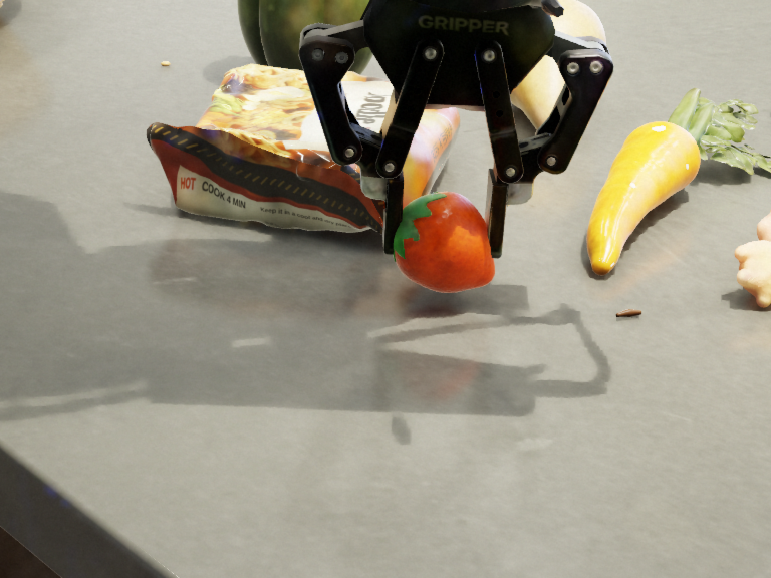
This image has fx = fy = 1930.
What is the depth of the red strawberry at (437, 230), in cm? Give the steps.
True size ≈ 4.6 cm
Edges: (429, 193), (451, 293)
Apparent size = √((451 - 429)² + (293 - 193)²) = 102 px
Distance from the camera = focal length · true size / apparent size = 1930 · 4.6 / 102 = 87.0 cm
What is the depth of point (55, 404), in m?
0.776
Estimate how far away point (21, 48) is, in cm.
117.9
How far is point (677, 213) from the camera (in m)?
1.003
